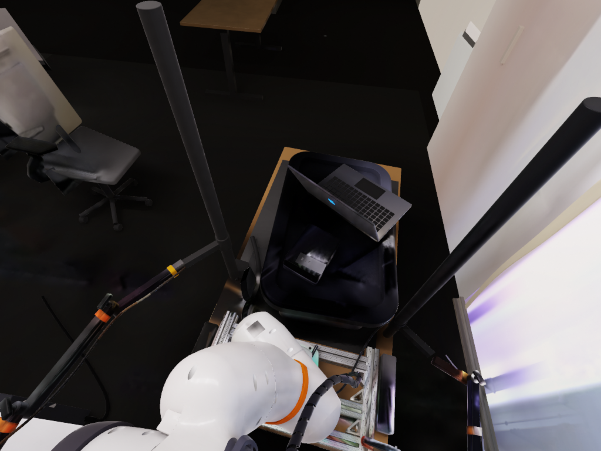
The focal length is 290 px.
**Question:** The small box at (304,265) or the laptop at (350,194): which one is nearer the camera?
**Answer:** the small box

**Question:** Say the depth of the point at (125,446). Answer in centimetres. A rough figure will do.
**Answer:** 26 centimetres

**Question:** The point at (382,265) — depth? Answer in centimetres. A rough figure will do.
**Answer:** 90 centimetres

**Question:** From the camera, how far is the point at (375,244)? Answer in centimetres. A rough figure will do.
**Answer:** 97 centimetres

